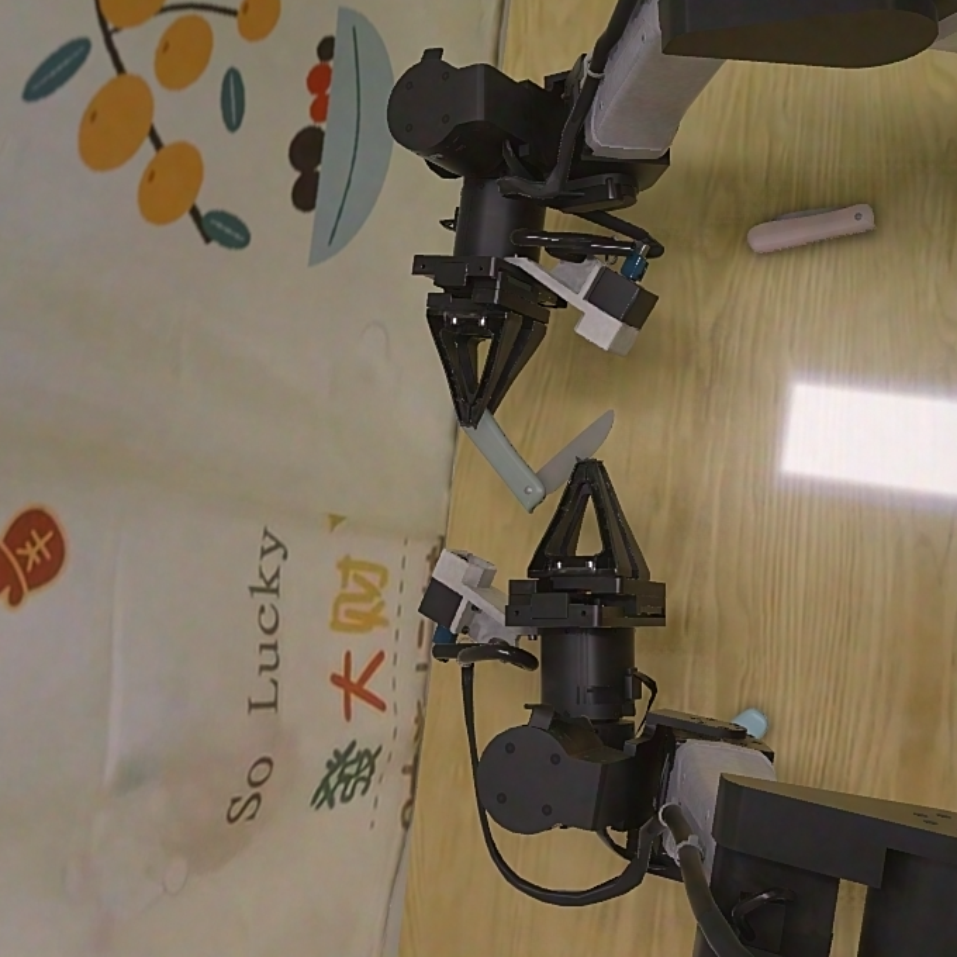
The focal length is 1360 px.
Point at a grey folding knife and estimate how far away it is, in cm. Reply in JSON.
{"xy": [500, 455], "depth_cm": 86.7}
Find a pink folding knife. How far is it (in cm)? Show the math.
Pixel: (824, 220)
Endpoints: (747, 239), (872, 212)
Size in pixels = sqrt((872 - 747)^2 + (239 - 212)^2) = 128 px
Physical size ≈ 9.1 cm
Depth = focal length * physical size / size in pixels = 1360 * 9.1 / 128 = 96.7 cm
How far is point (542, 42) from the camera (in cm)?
109.9
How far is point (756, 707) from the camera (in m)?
0.96
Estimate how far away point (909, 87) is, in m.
0.98
